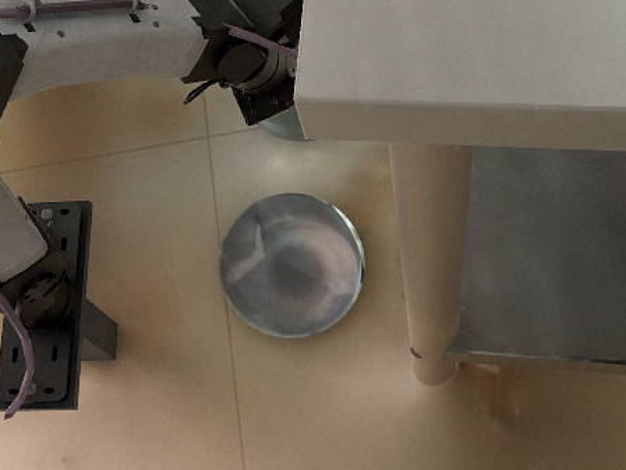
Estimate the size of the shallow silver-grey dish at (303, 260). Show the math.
Actual size ≈ 16.5 cm
Edges: (239, 317), (342, 214)
Apparent size = sqrt((342 - 239)^2 + (317 - 214)^2) = 146 px
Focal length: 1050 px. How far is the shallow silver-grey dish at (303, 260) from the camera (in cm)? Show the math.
Depth = focal length * actual size / apparent size = 1050 * 16.5 / 146 = 118.7 cm
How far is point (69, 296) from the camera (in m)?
1.03
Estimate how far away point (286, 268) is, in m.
1.22
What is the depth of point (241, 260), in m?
1.23
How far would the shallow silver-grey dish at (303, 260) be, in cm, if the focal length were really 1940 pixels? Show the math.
Depth = focal length * actual size / apparent size = 1940 * 16.5 / 146 = 219.2 cm
